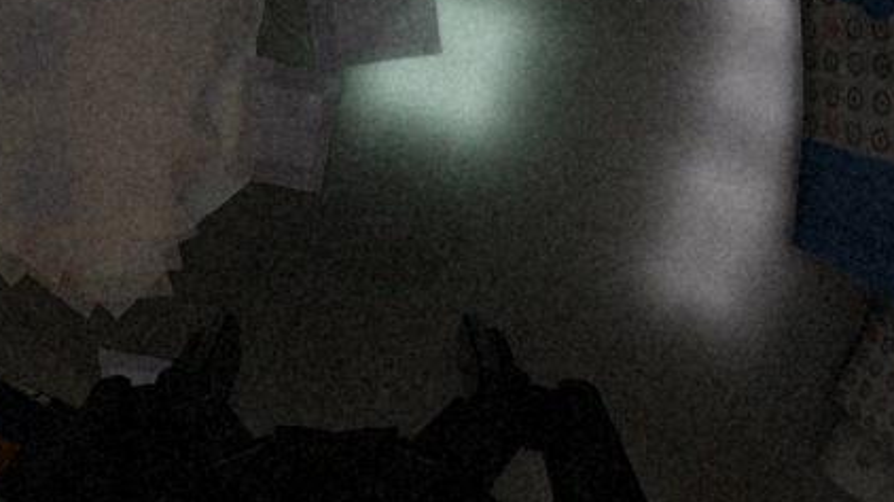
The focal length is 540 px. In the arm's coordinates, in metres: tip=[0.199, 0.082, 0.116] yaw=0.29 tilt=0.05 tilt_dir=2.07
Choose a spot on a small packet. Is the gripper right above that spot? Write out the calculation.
Small packet: at (346, 32)
Going straight down, the gripper lands at: (360, 237)
Offset right in the image ≈ -0.007 m
Offset up in the image ≈ 0.113 m
Image right, in the arm's axes = (cos(yaw), sin(yaw)) = (cos(0.29), sin(0.29)) = (0.958, 0.286)
Image up, in the arm's axes = (-sin(yaw), cos(yaw)) = (-0.286, 0.958)
Move = offset right · image right + offset up · image up = -0.007 · (0.958, 0.286) + 0.113 · (-0.286, 0.958) = (-0.039, 0.106) m
Goal = tip + move = (0.199, 0.082) + (-0.039, 0.106) = (0.160, 0.188) m
Distance to move = √((-0.039)² + 0.106²) = 0.113 m
Lined up (within 0.02 m)? 0.113 ≥ 0.02, so no
